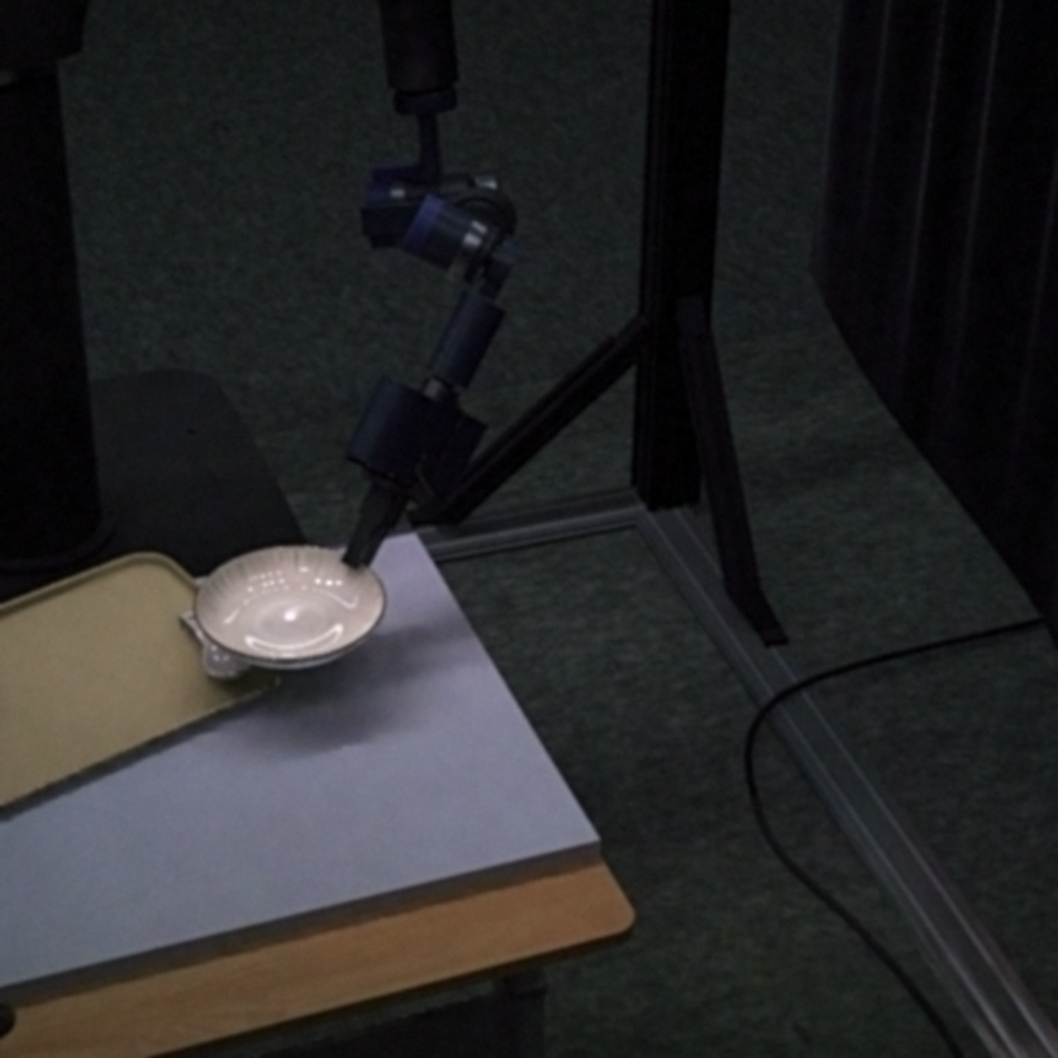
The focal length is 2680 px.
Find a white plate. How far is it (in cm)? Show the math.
Position in the image: (238, 610)
Opposite edges: (193, 606), (385, 606)
Span in the image = 385 − 193 = 192 px
Actual span ≈ 17.9 cm
Distance from the camera = focal length × actual span ÷ span in the image = 2680 × 17.9 ÷ 192 = 249.9 cm
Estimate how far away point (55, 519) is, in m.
2.993
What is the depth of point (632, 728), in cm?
345.8
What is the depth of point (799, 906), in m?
3.190
